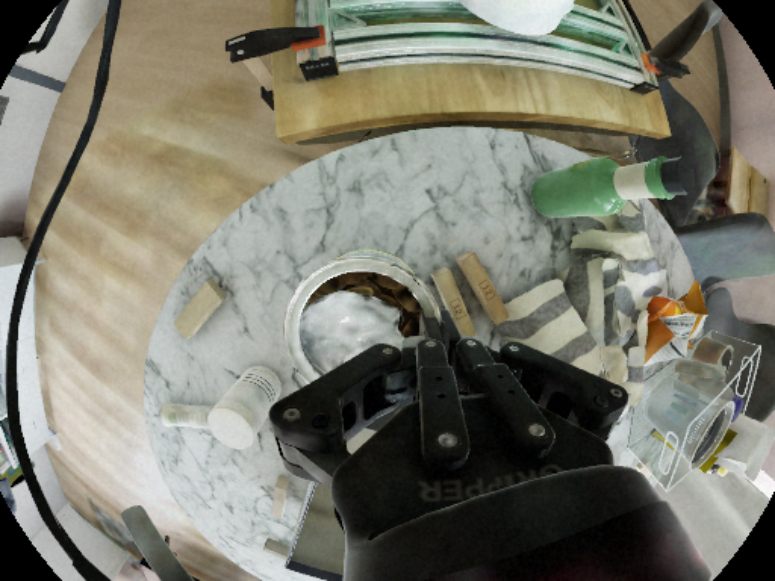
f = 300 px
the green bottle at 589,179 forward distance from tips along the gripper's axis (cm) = 4.4
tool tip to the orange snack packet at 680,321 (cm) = 36.8
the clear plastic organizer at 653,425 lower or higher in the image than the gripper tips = lower
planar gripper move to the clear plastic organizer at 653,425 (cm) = 36.5 right / 20.9 down
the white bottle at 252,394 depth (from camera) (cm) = 25.0
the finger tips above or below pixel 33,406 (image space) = above
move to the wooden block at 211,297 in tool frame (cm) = 20.6 left / 2.4 down / 10.6 forward
